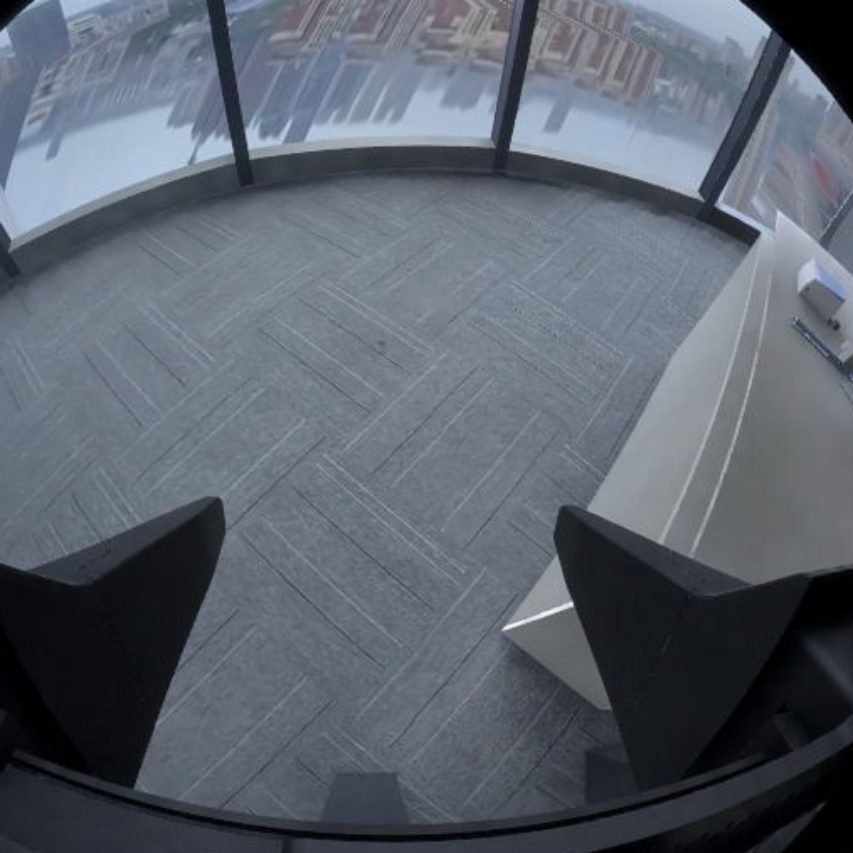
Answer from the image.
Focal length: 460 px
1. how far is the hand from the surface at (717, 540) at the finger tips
17.6 in from the fingertips.
